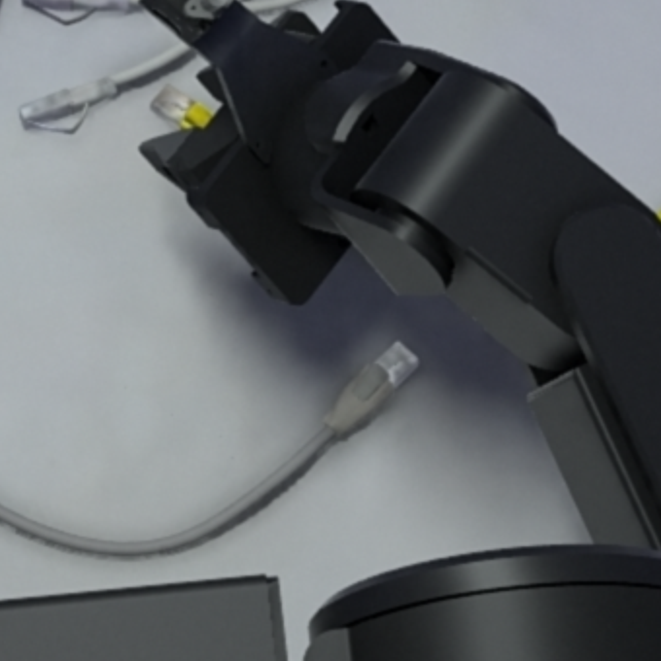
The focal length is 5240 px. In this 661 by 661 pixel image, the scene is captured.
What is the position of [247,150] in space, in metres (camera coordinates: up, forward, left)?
(0.066, 1.939, 0.031)

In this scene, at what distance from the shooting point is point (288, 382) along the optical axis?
206.6 cm

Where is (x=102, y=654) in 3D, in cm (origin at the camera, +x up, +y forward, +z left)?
(-9.3, 151.2, 6.6)

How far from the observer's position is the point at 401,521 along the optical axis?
2.047m

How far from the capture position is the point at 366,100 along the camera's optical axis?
190.6 centimetres

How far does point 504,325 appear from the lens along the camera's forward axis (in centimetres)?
190.2

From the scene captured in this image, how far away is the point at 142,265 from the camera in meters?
2.082

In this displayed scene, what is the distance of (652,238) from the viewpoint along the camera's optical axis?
73.58 inches

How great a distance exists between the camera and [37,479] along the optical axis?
205.0 cm

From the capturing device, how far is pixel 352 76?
1.925m

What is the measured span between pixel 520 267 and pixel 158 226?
0.260m

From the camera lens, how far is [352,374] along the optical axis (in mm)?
2068

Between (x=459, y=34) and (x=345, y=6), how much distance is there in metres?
0.166

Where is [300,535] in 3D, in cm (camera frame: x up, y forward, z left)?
(-8.0, 204.4, 1.2)
